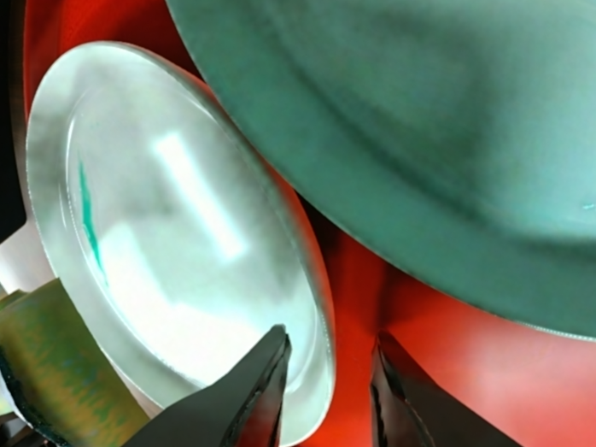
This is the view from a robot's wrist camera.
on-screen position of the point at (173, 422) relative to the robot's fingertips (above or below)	below
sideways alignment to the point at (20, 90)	21.2 centimetres left
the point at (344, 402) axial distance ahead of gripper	1.0 centimetres
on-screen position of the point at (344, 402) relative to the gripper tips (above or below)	below
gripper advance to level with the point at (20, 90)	10.1 centimetres
